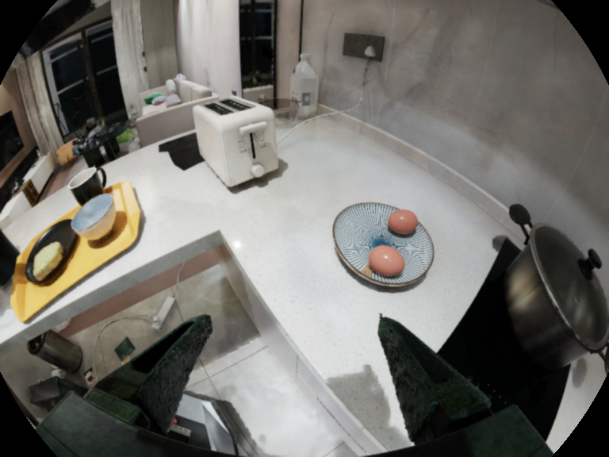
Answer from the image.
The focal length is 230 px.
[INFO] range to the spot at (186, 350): 7.7 centimeters.
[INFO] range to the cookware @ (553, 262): 20.5 centimeters.
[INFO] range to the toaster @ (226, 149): 40.9 centimeters.
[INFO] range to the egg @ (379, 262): 31.4 centimeters.
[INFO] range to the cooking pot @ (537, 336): 19.6 centimeters.
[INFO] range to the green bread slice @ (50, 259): 26.4 centimeters.
